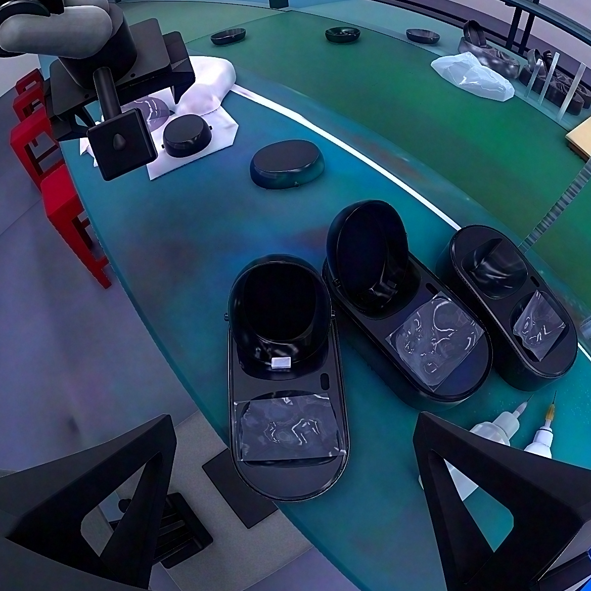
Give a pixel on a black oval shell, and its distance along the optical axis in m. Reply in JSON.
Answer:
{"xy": [262, 322], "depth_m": 0.267}

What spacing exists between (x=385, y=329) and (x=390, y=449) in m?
0.10

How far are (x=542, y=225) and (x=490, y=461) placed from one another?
1.038ft

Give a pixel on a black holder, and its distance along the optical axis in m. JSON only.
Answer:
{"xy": [289, 431], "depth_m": 0.234}

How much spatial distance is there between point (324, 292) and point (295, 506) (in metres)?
0.17

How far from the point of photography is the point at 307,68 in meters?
0.56

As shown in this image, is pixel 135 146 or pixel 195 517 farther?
pixel 195 517

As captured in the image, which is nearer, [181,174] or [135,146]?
[135,146]

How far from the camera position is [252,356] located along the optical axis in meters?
0.26

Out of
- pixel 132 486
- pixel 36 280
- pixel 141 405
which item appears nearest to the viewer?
pixel 132 486

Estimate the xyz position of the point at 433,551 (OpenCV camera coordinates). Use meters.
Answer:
(0.115, 0.213, 0.199)

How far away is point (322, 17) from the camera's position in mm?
761

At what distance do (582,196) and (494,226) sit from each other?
237 millimetres

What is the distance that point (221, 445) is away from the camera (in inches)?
29.68

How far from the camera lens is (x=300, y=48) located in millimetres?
620

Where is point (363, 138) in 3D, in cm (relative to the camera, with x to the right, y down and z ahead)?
(9.7, -22.4, 42.7)

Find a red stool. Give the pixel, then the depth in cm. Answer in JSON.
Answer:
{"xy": [58, 192], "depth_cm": 90.9}

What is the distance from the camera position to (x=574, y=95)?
1.605 feet

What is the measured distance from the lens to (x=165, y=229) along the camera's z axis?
1.212 feet

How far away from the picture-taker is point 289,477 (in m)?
0.20
